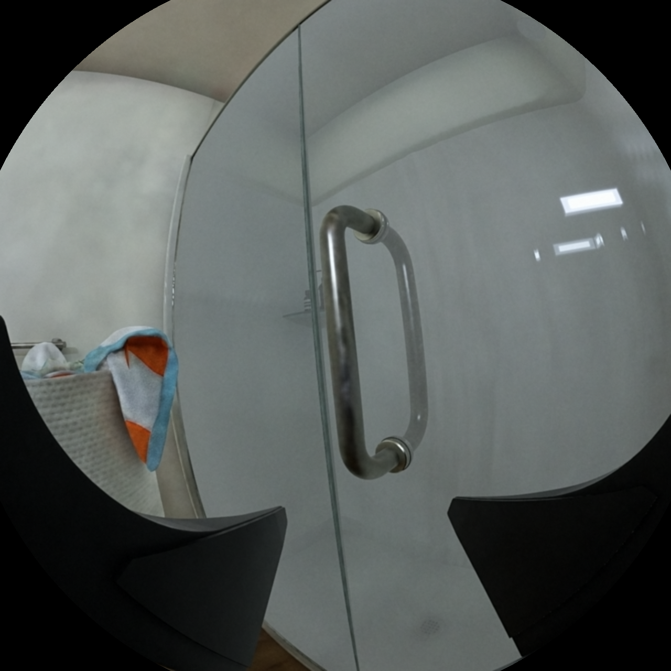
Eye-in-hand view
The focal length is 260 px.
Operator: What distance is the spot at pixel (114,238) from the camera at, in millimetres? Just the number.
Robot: 626
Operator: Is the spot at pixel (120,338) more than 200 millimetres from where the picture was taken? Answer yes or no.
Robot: Yes.
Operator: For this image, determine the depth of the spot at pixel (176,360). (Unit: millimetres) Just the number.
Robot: 375
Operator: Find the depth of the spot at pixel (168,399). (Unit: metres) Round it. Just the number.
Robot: 0.34
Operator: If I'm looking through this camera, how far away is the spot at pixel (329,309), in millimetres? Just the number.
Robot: 165
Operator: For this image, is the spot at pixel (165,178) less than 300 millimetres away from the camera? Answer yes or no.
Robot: No.
